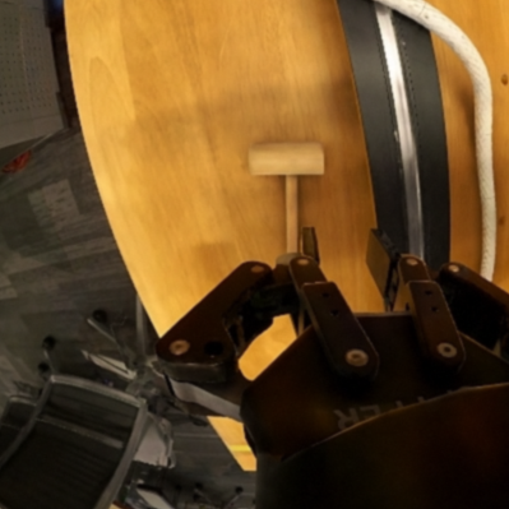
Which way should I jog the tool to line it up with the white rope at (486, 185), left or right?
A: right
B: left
A
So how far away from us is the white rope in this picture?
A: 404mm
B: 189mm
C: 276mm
C
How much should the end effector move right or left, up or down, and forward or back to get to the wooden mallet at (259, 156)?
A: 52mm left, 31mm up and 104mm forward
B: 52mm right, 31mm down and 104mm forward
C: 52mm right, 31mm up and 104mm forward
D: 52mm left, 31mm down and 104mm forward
A
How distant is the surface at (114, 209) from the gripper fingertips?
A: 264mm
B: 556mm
A
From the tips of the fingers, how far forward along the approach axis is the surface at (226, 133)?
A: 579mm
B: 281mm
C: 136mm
C
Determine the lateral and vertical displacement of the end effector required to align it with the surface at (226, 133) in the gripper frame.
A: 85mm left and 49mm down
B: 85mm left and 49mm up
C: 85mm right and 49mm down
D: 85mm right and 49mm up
B
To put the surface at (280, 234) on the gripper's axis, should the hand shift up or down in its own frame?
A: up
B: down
B
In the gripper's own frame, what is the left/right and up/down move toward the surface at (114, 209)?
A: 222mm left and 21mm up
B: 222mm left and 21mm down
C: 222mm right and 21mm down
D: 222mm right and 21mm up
B
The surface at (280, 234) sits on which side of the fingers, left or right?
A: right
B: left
B
